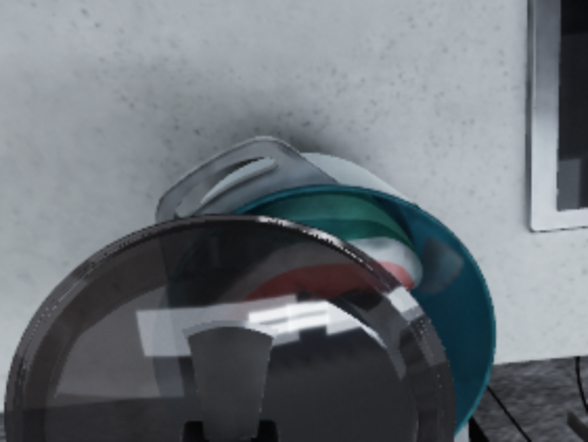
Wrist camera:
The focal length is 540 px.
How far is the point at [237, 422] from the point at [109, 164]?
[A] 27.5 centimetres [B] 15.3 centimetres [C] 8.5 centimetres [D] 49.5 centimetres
B
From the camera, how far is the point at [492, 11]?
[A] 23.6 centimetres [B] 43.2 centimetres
A
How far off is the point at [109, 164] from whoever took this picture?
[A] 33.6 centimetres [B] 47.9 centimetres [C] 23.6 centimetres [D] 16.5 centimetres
C
